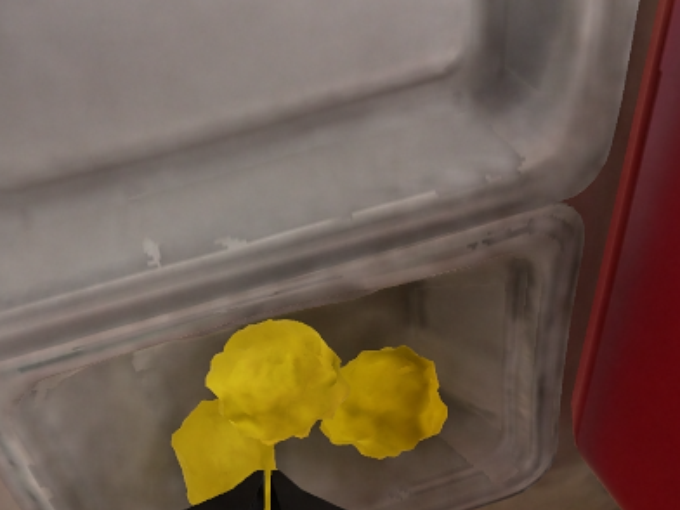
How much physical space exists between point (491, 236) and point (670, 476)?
109 millimetres

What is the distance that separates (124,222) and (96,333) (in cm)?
2.7

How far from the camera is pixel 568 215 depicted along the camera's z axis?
6.03 inches

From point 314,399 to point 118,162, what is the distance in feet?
0.295

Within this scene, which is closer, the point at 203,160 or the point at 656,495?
the point at 203,160

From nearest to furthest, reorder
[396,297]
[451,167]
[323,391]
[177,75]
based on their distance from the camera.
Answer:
[177,75]
[451,167]
[323,391]
[396,297]

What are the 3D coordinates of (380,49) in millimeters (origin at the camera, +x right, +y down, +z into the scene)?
(9, -46, 129)

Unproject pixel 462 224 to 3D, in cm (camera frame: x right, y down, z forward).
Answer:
(2.9, -0.7, 14.3)

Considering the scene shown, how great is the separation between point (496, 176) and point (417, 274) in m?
0.030

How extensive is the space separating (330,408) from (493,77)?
0.104 m

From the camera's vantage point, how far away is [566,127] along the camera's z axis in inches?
5.50

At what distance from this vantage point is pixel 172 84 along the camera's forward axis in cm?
11.7

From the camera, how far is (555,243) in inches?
6.07

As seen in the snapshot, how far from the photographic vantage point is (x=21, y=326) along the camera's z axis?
118 mm

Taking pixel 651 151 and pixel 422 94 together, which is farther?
pixel 651 151

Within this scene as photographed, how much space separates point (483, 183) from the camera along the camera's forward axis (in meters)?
0.139

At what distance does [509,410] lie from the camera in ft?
0.641

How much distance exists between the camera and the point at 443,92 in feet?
0.470

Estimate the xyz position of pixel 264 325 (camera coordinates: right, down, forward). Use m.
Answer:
(-0.023, 0.022, 0.169)

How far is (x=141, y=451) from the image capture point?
180mm

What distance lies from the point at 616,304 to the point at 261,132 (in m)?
0.138

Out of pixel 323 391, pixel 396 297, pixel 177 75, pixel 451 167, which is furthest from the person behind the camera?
pixel 396 297

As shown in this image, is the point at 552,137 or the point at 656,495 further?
the point at 656,495
